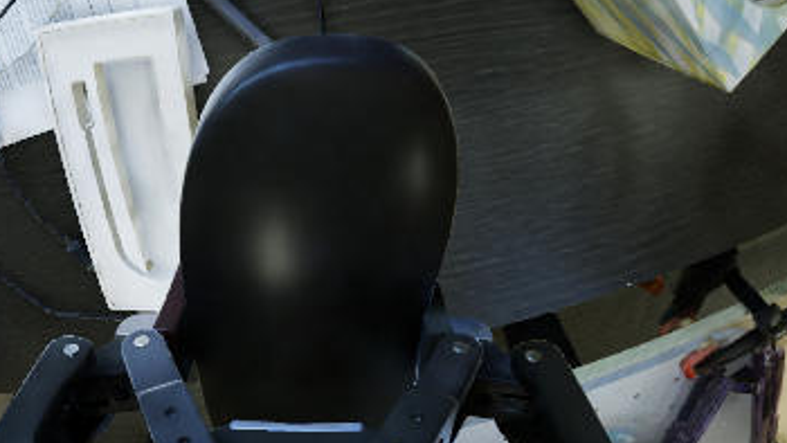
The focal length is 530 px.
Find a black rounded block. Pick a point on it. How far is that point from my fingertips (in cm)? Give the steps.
Where the fingertips would meet: at (307, 274), depth ≈ 18.0 cm
Black rounded block: at (279, 306), depth ≈ 13.4 cm
Ahead = object depth - fingertip depth = 13.4 - 18.0 = -4.6 cm
Right of the fingertips ≈ -0.5 cm
Down from the fingertips ≈ -0.2 cm
Total distance = √(ahead² + right² + down²) = √((-4.6)² + (-0.5)² + (-0.2)²) = 4.6 cm
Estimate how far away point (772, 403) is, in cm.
36.3
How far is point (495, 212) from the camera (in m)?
0.341
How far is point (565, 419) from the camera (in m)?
0.100
